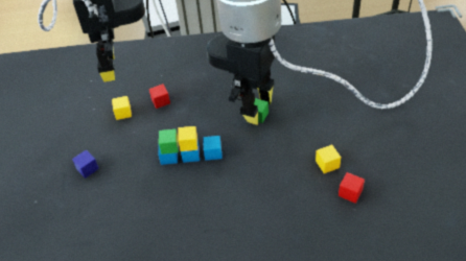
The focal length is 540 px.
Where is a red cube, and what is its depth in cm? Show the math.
Position in the image: (352, 182)
Opposite edges: (346, 199), (356, 175)
Span in the image = sqrt((356 - 346)^2 + (199 - 175)^2) = 26 px
Actual span ≈ 4.1 cm
Depth = focal length * actual span / span in the image = 540 * 4.1 / 26 = 85.2 cm
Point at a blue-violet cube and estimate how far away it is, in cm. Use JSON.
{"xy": [85, 166], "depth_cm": 93.1}
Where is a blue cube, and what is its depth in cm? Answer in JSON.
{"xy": [213, 151], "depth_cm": 93.3}
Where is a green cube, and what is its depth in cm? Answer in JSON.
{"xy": [166, 144], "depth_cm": 91.2}
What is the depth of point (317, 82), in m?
1.06
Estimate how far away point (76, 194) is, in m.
0.93
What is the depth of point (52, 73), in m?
1.16
